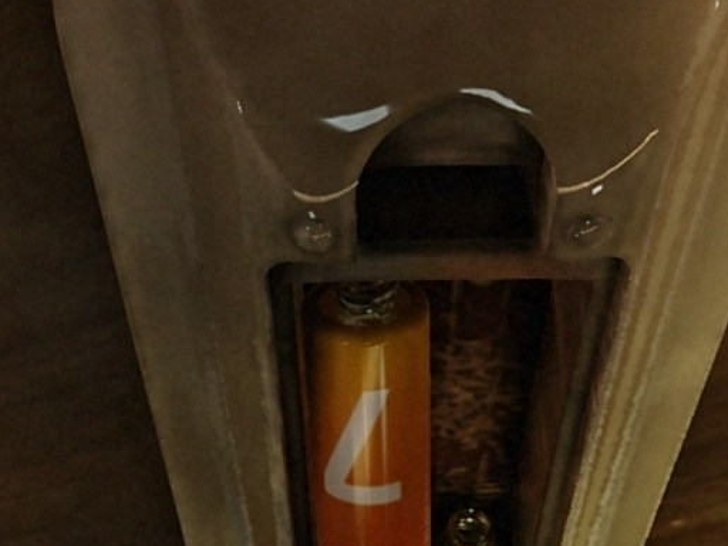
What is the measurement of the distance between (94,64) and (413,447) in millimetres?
39

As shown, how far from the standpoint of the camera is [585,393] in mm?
72

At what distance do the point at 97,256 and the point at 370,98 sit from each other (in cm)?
4.8

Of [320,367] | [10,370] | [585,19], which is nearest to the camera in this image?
[585,19]

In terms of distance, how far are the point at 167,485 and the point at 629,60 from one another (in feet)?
0.282

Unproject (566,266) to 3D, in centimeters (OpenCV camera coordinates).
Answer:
(1.4, 0.0, 6.3)

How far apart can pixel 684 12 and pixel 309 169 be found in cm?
2.3

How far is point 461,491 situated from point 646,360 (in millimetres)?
33

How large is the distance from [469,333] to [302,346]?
0.053 feet

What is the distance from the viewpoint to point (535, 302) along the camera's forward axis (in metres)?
0.079

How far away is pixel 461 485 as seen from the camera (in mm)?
99

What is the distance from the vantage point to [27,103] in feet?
0.258

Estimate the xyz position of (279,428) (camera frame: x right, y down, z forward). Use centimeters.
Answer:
(-0.6, 1.2, 7.1)

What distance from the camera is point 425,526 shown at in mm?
81

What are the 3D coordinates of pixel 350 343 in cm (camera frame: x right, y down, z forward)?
(-0.1, 0.5, 6.8)

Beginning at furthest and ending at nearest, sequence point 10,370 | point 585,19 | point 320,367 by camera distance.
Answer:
point 10,370 > point 320,367 > point 585,19

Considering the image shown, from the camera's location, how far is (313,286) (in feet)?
0.253

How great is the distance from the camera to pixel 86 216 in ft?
0.287

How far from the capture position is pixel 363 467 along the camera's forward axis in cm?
7.4

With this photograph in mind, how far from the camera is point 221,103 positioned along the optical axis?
5.2 centimetres

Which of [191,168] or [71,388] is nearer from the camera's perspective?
[191,168]

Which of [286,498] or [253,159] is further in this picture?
[286,498]

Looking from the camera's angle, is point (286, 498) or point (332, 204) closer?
point (332, 204)
